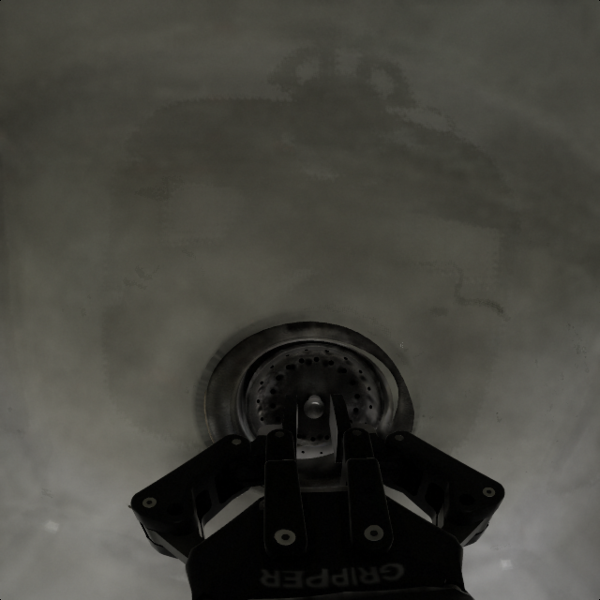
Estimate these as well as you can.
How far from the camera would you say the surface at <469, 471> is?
3.3 inches or so.

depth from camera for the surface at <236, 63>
I'd estimate 3.2 inches.

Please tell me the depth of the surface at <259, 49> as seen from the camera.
The camera is 3.0 inches from the surface at <259, 49>.

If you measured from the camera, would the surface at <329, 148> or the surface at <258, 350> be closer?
The surface at <329, 148> is the nearer one.

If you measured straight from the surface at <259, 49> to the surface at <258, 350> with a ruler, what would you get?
It comes to 5.1 inches.

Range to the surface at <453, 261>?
It's about 4.9 inches away.

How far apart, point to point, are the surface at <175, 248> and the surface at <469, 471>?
The distance is about 6.1 inches.

